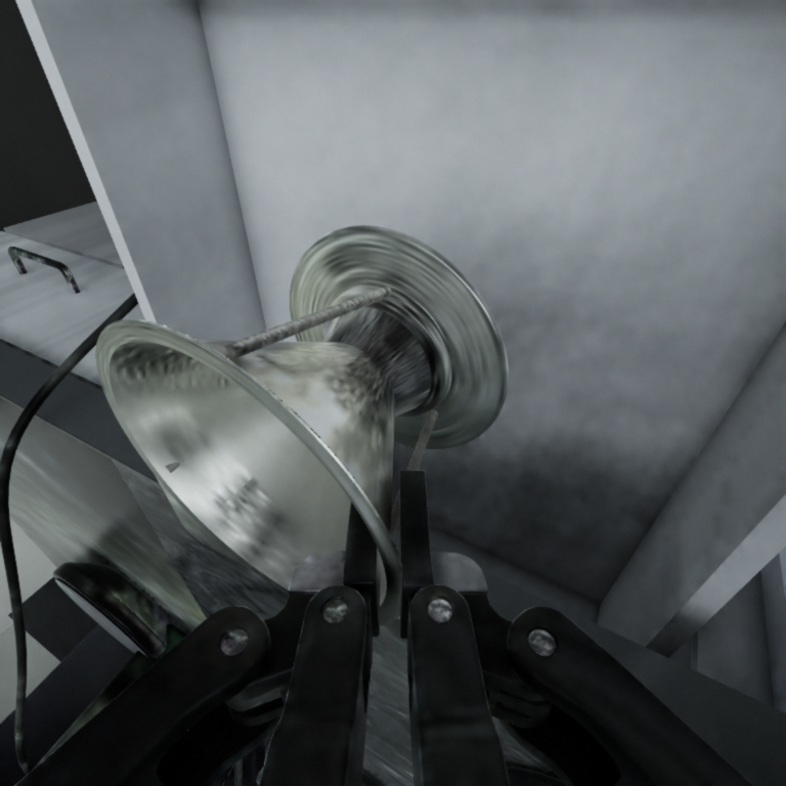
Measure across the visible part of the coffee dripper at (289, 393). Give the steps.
Real size ≈ 13.0 cm
Edges: (213, 549), (372, 226)
Size in the image = √((372 − 213)² + (549 − 226)²) = 360 px
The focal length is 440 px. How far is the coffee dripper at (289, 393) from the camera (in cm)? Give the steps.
Depth = focal length × real size ÷ size in the image = 440 × 13.0 ÷ 360 = 15.9 cm
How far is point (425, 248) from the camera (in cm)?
14.0
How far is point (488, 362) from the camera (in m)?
0.152
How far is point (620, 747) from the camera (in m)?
0.068
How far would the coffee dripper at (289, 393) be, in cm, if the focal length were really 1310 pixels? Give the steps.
Depth = focal length × real size ÷ size in the image = 1310 × 13.0 ÷ 360 = 47.3 cm
